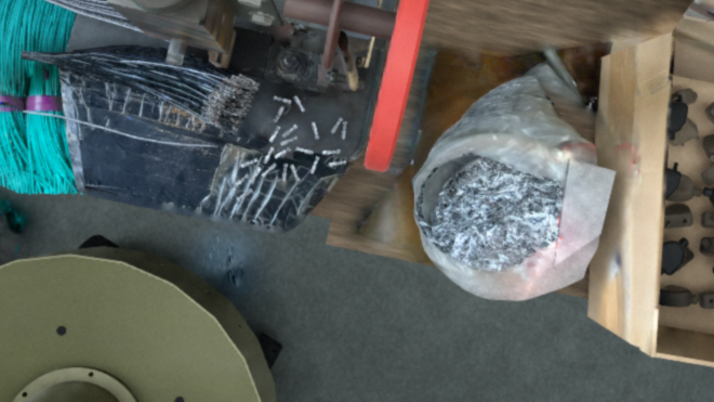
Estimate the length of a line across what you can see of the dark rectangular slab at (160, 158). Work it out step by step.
Actual size ≈ 24.0 cm
Opposite edges: (64, 127), (313, 209)
Size in pixels = √((313 - 64)² + (209 - 127)²) = 262 px
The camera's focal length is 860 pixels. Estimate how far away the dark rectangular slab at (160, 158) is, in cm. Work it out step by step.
Depth = focal length · actual size / size in pixels = 860 · 24.0 / 262 = 78.8 cm
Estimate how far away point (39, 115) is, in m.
0.814
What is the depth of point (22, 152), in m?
0.816
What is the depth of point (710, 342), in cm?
83.3
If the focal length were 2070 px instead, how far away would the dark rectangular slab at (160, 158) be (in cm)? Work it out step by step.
Depth = focal length · actual size / size in pixels = 2070 · 24.0 / 262 = 189.6 cm
